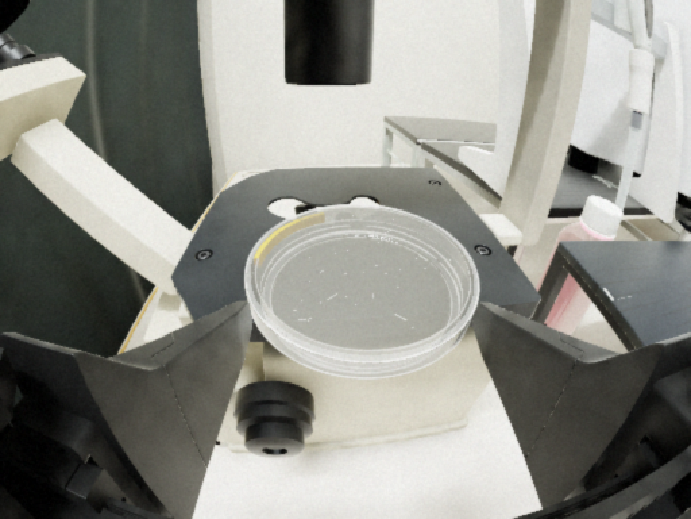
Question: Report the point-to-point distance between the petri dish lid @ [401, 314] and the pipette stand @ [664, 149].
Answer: Straight line: 44.4 cm.

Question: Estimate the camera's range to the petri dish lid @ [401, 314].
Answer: That's 10.3 cm.

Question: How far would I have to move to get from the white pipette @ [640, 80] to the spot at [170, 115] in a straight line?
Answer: Roughly 70.4 cm in a straight line.

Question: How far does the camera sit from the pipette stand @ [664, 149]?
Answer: Its depth is about 24.0 cm.

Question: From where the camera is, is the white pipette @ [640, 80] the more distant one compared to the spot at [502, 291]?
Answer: Yes.

